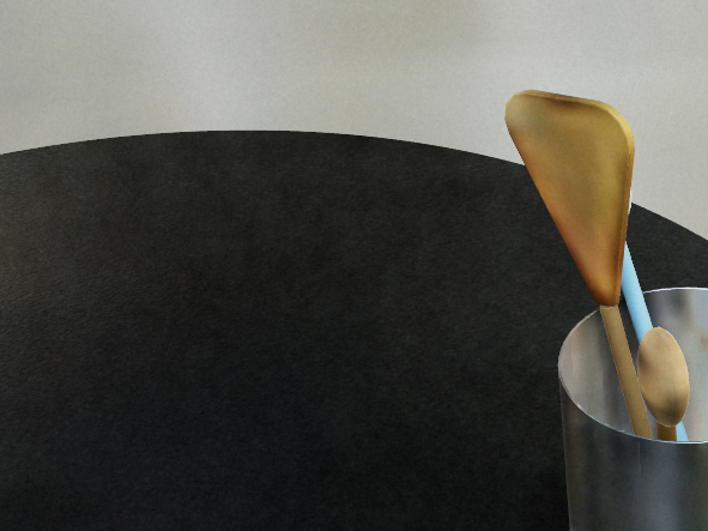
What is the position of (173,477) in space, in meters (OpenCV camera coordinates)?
(-0.110, 0.129, 1.052)

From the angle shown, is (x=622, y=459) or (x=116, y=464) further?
(x=116, y=464)

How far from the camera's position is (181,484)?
1.04 meters

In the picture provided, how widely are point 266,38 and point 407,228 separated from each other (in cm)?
46.7

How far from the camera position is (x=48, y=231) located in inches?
51.25

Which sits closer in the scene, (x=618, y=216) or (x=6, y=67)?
(x=618, y=216)

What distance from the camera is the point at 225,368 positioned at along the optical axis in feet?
3.73

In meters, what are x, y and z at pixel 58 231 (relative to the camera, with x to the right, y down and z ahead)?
(-0.222, -0.025, 1.300)

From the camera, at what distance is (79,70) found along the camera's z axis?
1691mm

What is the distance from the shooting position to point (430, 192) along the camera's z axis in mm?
1283

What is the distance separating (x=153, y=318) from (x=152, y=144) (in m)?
0.24

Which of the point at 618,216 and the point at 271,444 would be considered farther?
the point at 271,444

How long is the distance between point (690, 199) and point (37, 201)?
2.276 ft

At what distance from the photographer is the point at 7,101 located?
171.7 cm

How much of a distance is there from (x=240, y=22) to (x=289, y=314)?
0.54m

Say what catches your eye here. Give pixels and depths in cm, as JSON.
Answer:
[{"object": "wooden spoon", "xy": [660, 351], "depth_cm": 75.8}, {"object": "wooden spatula", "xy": [585, 145], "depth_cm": 83.3}]

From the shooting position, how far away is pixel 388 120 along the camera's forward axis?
1697 mm

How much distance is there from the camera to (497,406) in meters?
1.07
